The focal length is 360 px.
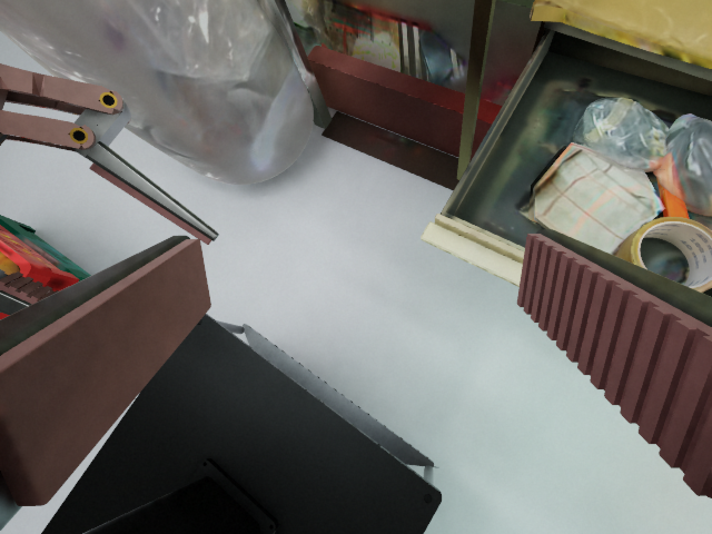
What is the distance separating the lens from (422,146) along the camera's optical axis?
1113 millimetres

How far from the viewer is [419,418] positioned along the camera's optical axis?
91.1 cm

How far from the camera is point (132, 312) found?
0.064 metres

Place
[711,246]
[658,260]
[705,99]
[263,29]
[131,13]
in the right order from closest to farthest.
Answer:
[711,246] → [658,260] → [705,99] → [131,13] → [263,29]

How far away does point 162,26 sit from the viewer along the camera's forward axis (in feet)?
2.260

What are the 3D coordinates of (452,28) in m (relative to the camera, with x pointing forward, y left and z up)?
(0.820, -0.218, 0.540)

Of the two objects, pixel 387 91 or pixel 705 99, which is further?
pixel 387 91

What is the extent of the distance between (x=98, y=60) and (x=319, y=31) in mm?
579

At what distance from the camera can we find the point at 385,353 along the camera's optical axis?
971mm

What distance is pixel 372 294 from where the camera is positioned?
1022 millimetres

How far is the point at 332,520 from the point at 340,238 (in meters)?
0.701

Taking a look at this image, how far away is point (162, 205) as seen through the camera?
0.165 metres

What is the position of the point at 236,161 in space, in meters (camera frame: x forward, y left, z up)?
(0.971, 0.320, 0.281)

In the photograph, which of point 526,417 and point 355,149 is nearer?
point 526,417

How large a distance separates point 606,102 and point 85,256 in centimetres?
150.5

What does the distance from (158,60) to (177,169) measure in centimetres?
61.1

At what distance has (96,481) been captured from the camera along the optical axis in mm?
691
